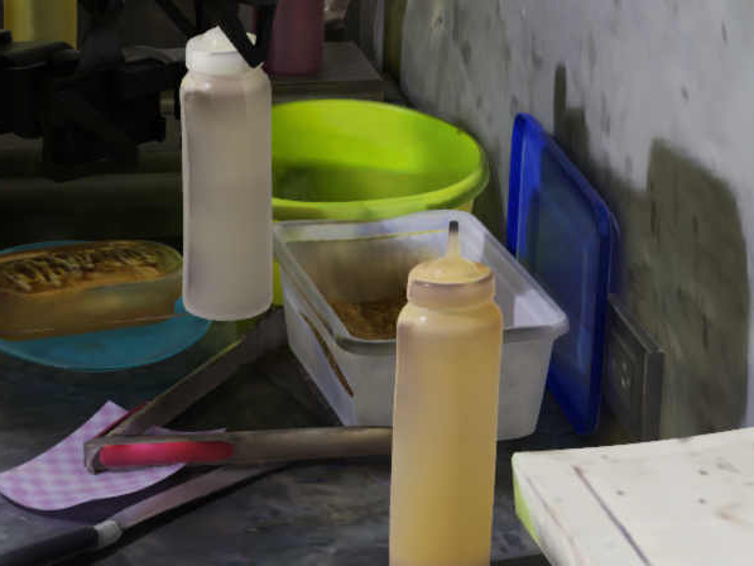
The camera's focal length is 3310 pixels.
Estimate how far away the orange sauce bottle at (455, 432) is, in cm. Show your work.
Actual size ≈ 6.8 cm
Endpoints: (393, 430), (496, 434)
Apparent size = √((496 - 393)² + (434 - 430)²) = 103 px
Distance from the camera = focal length × actual size / apparent size = 3310 × 6.8 / 103 = 218.5 cm
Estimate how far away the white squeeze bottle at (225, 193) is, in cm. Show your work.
Actual size ≈ 18.1 cm
Endpoints: (225, 76), (227, 320)
Apparent size = √((227 - 225)² + (320 - 76)²) = 244 px
Distance from the camera = focal length × actual size / apparent size = 3310 × 18.1 / 244 = 245.5 cm
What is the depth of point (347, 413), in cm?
243.6
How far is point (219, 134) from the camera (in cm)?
232.5
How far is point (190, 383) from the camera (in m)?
2.490
